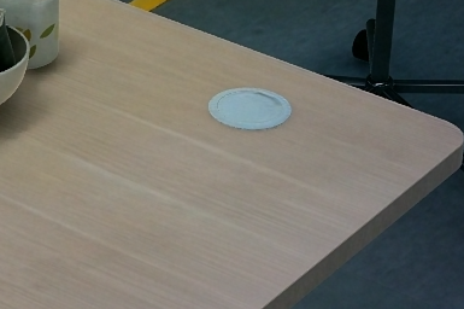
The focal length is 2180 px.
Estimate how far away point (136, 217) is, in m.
1.861
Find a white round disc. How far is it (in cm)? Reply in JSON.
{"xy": [241, 106], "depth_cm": 202.0}
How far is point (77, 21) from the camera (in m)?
2.168
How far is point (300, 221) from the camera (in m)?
1.858
